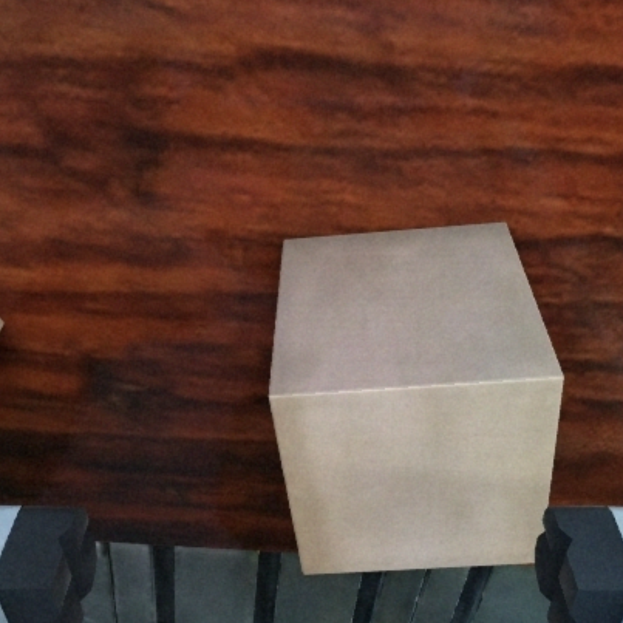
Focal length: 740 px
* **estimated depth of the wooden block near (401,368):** 15.0 centimeters
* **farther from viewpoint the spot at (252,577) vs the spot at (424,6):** The spot at (252,577)
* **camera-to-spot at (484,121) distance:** 17.3 centimeters
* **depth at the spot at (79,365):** 22.2 centimeters
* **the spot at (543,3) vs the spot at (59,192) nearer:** The spot at (543,3)
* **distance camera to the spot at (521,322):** 15.7 centimeters
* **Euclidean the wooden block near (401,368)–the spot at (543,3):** 8.4 centimeters
